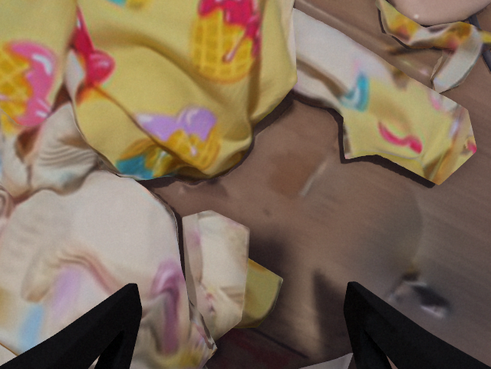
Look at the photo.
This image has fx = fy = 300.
**How far above or below the gripper's pointing line is the yellow fabric scrap at (423,115) in the wrist camera image? Report lengths in millimetres.**
up 43 mm

**What's the approach-axis offset to the yellow fabric scrap at (423,115) from the fingertips? Report lengths in millimetres.**
around 105 mm

**What up/down adjustment of the end effector, in its own frame, centers it on the small fabric scrap at (456,44)? Report lengths in millimetres.**
up 83 mm

**How far would the fingers have to move in a straight line to touch the cream offcut at (215,247)? Report lengths in millimetres.**
around 97 mm

**Under 200 mm from my fingertips to the point at (215,86)?**
yes

**How far ahead of your fingertips is the small fabric scrap at (456,44), counting only the way the gripper faces? Report lengths in millimetres.**
around 152 mm

**How far ahead of the fingertips, along the approach axis, is the point at (346,360)? Report lengths in millimetres.**
around 55 mm

